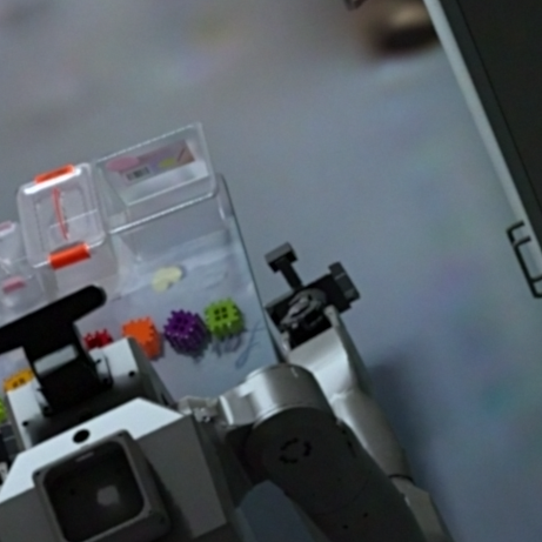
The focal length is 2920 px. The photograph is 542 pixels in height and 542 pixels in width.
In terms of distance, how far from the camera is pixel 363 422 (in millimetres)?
4111

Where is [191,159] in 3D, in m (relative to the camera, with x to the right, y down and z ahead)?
(-0.134, -0.187, 4.895)

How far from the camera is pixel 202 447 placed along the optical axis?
11.373ft

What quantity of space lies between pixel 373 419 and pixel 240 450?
1.601 feet

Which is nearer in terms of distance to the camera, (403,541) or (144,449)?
(144,449)

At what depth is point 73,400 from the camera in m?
3.65

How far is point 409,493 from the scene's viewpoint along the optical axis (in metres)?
4.04

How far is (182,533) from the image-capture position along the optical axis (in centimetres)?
342.5

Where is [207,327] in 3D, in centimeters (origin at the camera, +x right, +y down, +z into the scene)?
(-10.2, 9.1, 472.2)

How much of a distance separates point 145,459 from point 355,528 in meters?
0.42

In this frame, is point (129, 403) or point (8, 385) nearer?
point (129, 403)

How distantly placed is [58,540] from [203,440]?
213 mm

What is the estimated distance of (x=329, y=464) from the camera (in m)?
3.69

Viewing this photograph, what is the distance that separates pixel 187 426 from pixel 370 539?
1.421 ft

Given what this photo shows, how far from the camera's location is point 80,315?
3615 mm

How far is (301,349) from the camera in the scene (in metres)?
4.23

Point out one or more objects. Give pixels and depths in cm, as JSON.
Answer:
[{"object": "small clear container", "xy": [25, 288], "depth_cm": 484.3}, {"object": "large clear box", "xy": [133, 198], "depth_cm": 493.6}, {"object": "clear case", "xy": [69, 245], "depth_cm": 479.4}]

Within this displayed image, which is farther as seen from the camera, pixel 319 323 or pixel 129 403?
pixel 319 323
